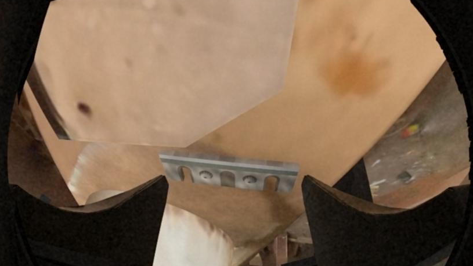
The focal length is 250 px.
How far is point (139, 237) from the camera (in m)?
0.10
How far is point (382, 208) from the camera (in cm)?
8.0
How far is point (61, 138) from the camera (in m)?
0.09
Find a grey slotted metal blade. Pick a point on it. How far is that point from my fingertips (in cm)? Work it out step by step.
Where the fingertips would meet: at (233, 173), depth ≈ 14.6 cm
Grey slotted metal blade: at (251, 168), depth ≈ 14.3 cm
Ahead = object depth - fingertip depth = 14.3 - 14.6 = -0.3 cm
Right of the fingertips ≈ 1.1 cm
Down from the fingertips ≈ -0.4 cm
Distance = √(ahead² + right² + down²) = √((-0.3)² + 1.1² + (-0.4)²) = 1.2 cm
